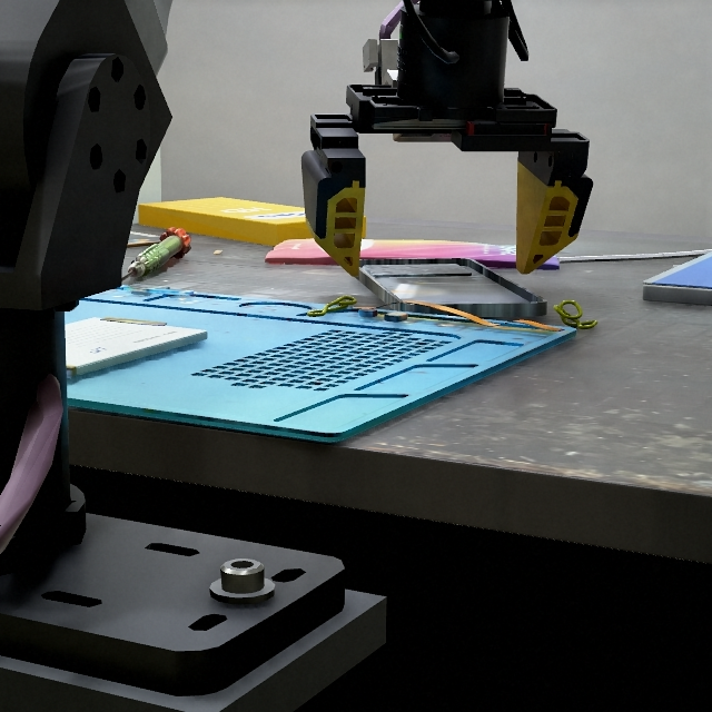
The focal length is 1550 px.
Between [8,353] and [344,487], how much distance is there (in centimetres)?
19.3

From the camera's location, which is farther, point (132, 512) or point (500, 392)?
point (132, 512)

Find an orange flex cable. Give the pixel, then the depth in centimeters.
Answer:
(453,310), 75.3 centimeters

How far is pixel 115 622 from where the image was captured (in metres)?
0.338

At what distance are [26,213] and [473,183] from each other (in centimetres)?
90.3

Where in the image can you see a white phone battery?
(112,346)

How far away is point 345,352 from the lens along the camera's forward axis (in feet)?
2.241

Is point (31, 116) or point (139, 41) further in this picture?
point (139, 41)

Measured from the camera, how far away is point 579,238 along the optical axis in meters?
1.126

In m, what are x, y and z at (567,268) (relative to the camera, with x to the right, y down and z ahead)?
(0.132, -0.055, 0.969)

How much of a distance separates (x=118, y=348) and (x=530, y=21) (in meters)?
0.645

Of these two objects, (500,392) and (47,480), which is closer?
(47,480)

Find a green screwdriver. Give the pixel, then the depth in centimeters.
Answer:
(180, 243), 99.1 centimeters

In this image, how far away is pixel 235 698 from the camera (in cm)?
32.3

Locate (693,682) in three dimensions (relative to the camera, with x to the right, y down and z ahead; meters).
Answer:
(0.258, 0.250, 1.187)

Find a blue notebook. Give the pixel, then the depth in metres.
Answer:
(664, 288), 0.834 metres

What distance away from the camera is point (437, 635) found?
4.214ft

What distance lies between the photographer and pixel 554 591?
1228mm

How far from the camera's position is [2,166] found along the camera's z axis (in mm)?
358

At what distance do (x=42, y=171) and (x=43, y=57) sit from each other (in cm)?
2.7

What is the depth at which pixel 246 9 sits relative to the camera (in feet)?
4.312
